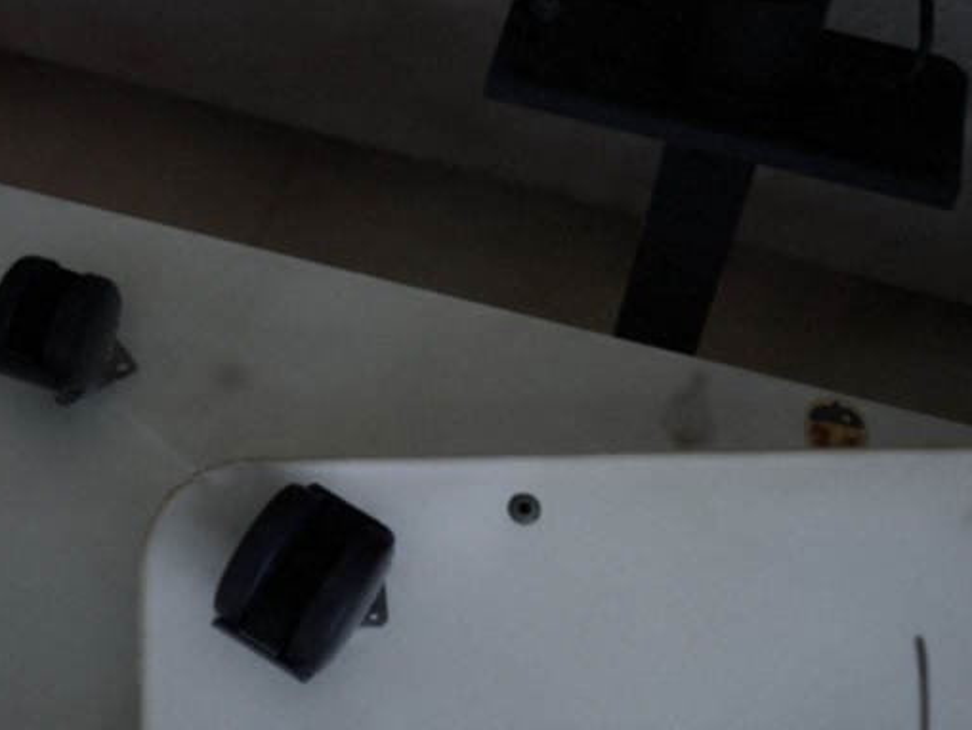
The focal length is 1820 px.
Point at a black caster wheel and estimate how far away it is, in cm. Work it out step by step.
Pixel: (71, 358)
Edge pixels: (45, 391), (84, 273)
Apparent size = sqrt((84 - 45)^2 + (391 - 273)^2) = 124 px
Physical size: about 4.4 cm
Distance from the camera = focal length * physical size / apparent size = 1820 * 4.4 / 124 = 64.6 cm
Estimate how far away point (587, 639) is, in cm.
53.4
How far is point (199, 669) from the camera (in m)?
0.516
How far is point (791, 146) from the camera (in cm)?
78.7
